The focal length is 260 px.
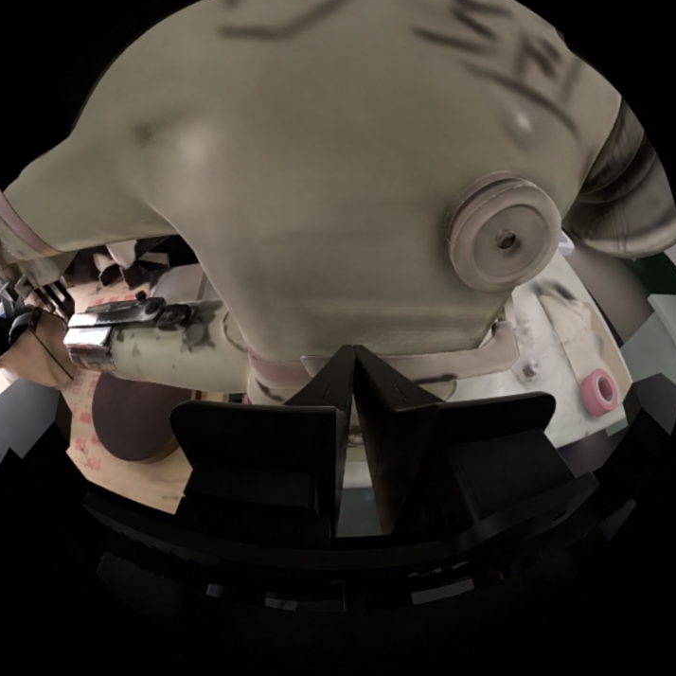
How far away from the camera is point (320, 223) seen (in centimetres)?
7.7

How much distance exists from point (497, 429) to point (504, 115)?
0.080 m

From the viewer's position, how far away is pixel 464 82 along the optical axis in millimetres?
39

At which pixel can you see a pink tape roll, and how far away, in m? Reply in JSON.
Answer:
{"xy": [605, 392], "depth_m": 0.302}

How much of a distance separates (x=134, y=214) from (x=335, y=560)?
0.130 m

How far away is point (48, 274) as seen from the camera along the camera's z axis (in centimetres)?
11.5

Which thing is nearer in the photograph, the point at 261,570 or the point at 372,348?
the point at 261,570

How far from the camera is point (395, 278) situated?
0.308ft

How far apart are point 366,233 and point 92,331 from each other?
289mm

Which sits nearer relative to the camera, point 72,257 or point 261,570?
point 261,570

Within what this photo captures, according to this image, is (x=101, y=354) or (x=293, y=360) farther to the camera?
(x=101, y=354)

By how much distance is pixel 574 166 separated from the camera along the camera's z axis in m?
0.050

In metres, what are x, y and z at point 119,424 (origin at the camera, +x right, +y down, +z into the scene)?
(-0.287, 0.118, 0.251)

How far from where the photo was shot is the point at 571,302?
0.446m

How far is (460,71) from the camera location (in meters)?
0.036

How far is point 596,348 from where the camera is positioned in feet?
1.228

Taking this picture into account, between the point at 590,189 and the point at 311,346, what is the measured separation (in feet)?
0.497

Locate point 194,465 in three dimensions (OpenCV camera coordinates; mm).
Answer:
(-27, 25, 41)
